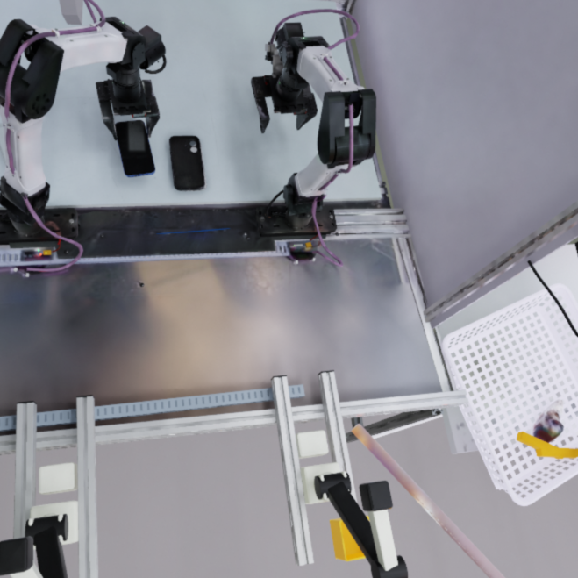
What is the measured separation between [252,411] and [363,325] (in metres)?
0.352

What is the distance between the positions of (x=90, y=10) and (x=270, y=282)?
718 mm

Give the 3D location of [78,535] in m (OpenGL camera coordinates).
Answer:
(-0.378, -0.442, -0.979)

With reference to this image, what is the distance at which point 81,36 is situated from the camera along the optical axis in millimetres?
943

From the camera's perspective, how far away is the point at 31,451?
1012 millimetres

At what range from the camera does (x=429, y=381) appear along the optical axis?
1309 mm

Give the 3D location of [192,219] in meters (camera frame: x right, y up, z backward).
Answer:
(-0.234, 0.168, -1.323)

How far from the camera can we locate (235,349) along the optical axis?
123.4 cm

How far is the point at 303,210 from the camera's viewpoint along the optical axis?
1279 mm

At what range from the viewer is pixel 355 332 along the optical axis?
131.2 cm

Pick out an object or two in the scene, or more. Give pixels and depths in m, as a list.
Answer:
- black phone case (182, 168): 1.356 m

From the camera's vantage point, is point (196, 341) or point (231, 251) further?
point (231, 251)

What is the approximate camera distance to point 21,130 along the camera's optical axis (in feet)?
3.089

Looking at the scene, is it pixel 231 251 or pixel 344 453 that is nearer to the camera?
pixel 344 453

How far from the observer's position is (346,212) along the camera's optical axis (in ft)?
4.688

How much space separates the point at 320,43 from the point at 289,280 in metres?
0.528

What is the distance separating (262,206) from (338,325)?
0.364m
